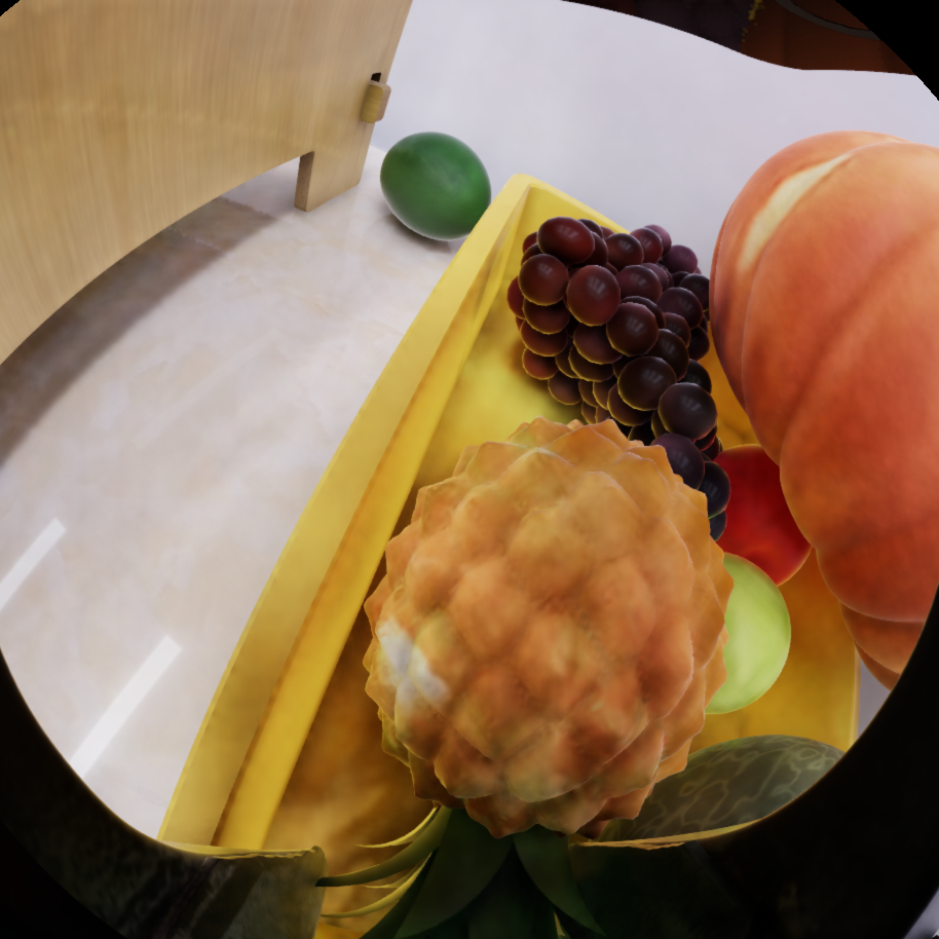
Q: Looking at the image, is the spot at column 75, row 752 situated on the gripper's left or right?
A: left
Q: Nearer to the end effector: the green oval fruit or the spot at column 58, row 294?
A: the spot at column 58, row 294
Q: Tell me the distance from the viewpoint to the spot at column 350, row 41. In centimetres, please.
A: 13.2 centimeters
Q: In the direction the gripper is pointing, how far off is the spot at column 75, row 752? In centimetres, please.
A: 1.7 centimeters
Q: Move the jaws to point at the spot at column 350, row 41: how far each way? In centimetres, please.
A: left by 4.2 centimeters; up by 31.2 centimeters
